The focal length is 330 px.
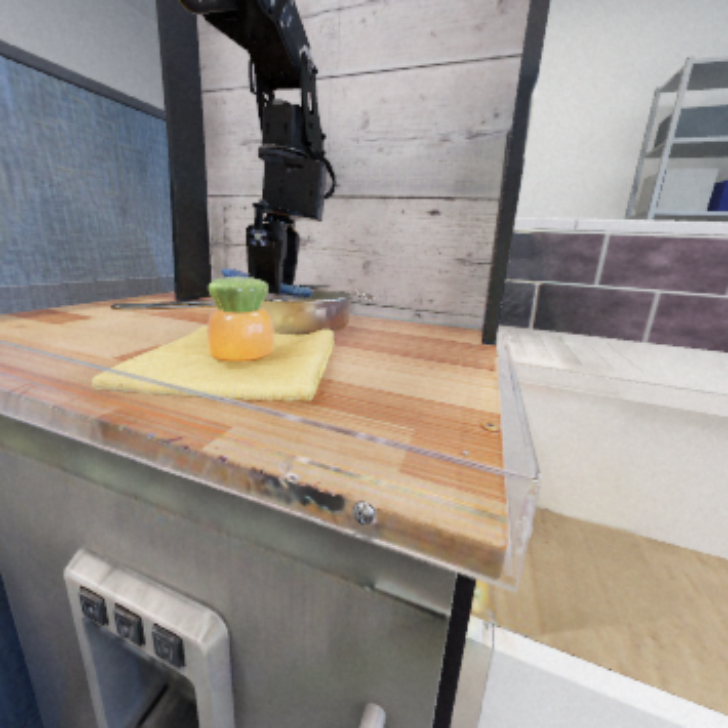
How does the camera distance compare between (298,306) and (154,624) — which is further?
(298,306)

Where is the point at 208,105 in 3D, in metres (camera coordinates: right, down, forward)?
(-0.171, -0.292, 0.336)

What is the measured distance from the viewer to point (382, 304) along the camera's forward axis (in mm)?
343

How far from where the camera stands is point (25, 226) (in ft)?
1.079

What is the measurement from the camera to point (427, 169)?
0.930 feet

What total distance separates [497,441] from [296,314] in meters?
0.176

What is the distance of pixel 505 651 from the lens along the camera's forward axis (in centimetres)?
18.7

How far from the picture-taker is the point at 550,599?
0.695 feet

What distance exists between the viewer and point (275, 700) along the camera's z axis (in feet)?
0.655

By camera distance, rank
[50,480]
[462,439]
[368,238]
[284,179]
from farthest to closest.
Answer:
[368,238], [284,179], [50,480], [462,439]

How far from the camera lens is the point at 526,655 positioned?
185mm

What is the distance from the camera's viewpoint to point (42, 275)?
1.157ft

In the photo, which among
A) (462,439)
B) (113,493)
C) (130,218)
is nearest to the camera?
(462,439)

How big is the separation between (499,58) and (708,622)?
1.322 feet

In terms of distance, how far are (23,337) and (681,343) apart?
52.9 cm

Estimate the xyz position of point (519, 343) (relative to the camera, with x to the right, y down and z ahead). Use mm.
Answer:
(135, -24, 283)

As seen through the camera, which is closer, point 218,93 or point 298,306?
point 298,306

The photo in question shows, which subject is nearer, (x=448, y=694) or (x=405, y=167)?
(x=448, y=694)

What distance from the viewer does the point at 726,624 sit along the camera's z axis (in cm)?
20.4

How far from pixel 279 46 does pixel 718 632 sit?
446mm

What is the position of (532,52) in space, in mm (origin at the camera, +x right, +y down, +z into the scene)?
(115, -215, 198)

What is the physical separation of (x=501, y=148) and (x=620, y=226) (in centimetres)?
62.3

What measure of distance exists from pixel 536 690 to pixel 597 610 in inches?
2.25
